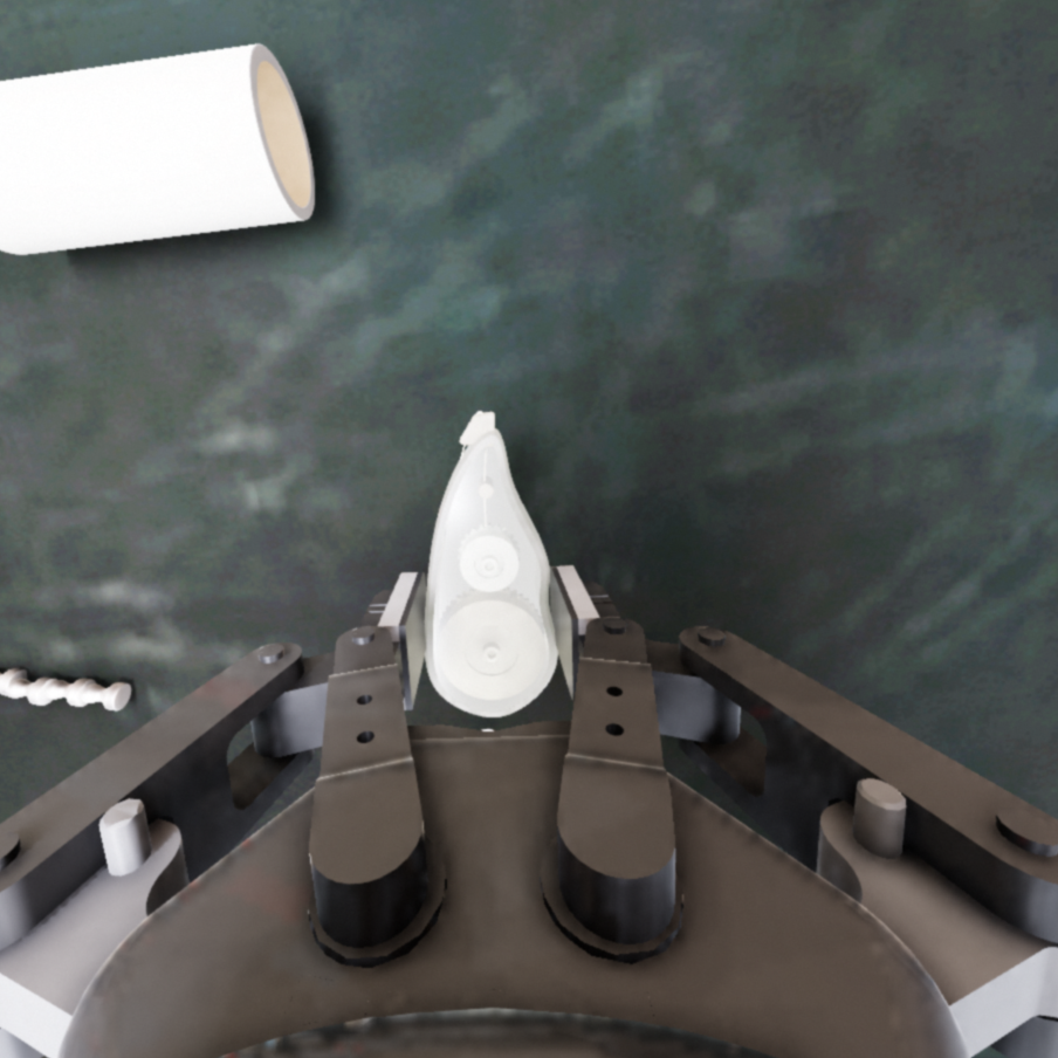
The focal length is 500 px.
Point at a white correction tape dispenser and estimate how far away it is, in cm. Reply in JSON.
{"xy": [516, 657], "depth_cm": 14.9}
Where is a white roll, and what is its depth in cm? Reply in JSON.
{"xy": [193, 179], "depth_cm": 14.4}
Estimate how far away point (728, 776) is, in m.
0.093
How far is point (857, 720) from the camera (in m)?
0.077
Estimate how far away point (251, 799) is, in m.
0.093
